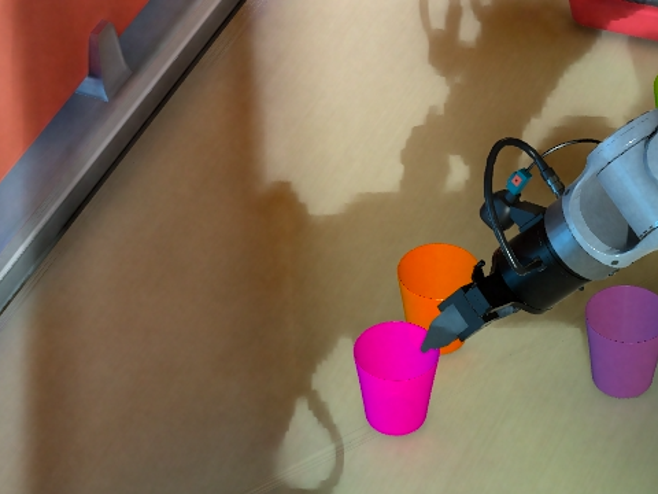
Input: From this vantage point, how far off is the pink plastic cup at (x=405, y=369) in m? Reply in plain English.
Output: The pink plastic cup at (x=405, y=369) sits 2.44 metres from the camera.
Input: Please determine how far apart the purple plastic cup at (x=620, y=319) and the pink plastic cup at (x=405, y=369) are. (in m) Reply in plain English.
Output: The Euclidean distance from the purple plastic cup at (x=620, y=319) to the pink plastic cup at (x=405, y=369) measures 0.20 metres.
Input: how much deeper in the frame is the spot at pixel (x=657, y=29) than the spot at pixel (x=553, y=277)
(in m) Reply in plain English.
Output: With the spot at pixel (x=553, y=277) set to zero depth, the spot at pixel (x=657, y=29) sits at 0.60 metres.
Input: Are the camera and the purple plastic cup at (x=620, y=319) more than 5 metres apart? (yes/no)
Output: no
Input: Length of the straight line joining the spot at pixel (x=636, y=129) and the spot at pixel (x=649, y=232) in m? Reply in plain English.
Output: The spot at pixel (x=636, y=129) and the spot at pixel (x=649, y=232) are 0.08 metres apart.
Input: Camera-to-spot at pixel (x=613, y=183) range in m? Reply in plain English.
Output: The distance from the camera to the spot at pixel (x=613, y=183) is 2.16 metres.
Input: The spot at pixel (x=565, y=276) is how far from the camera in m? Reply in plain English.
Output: As far as I can tell, the spot at pixel (x=565, y=276) is 2.22 metres from the camera.
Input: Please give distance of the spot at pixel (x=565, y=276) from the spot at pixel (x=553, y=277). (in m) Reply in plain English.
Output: From the spot at pixel (x=565, y=276) to the spot at pixel (x=553, y=277) it is 0.01 metres.
